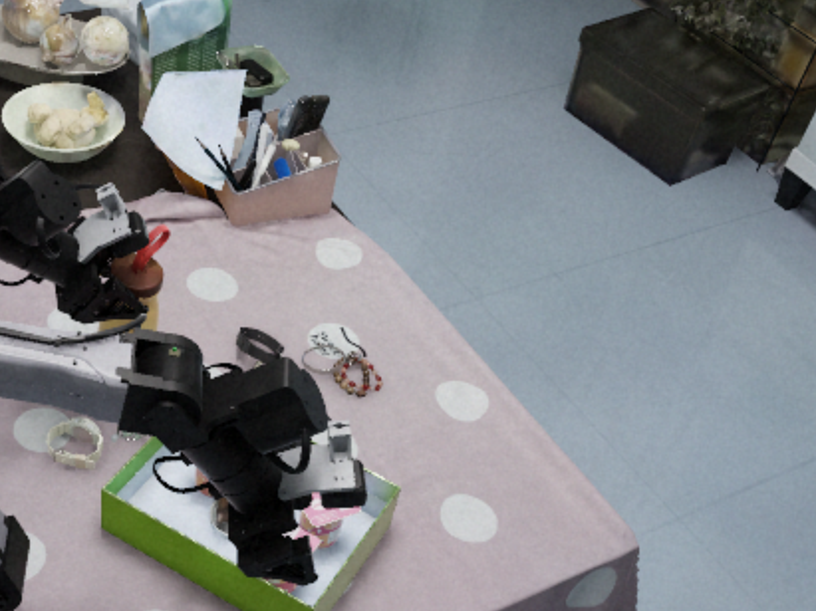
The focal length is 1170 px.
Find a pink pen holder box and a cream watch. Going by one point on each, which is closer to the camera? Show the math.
Pink pen holder box: at (302, 193), depth ≈ 176.0 cm
Cream watch: at (90, 433), depth ≈ 141.8 cm
Comparison: 141.8 < 176.0
Closer: cream watch
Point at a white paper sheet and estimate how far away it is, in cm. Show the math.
Pixel: (193, 98)
Opposite edges: (145, 115), (236, 130)
Size in the image = √((236 − 145)² + (130 − 115)²) = 92 px
Real size ≈ 13.8 cm
Depth = focal length × real size ÷ size in the image = 1170 × 13.8 ÷ 92 = 175.5 cm
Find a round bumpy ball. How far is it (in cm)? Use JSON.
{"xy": [28, 14], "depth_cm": 189.4}
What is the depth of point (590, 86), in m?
2.84
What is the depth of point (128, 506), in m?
1.29
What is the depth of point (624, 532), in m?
1.42
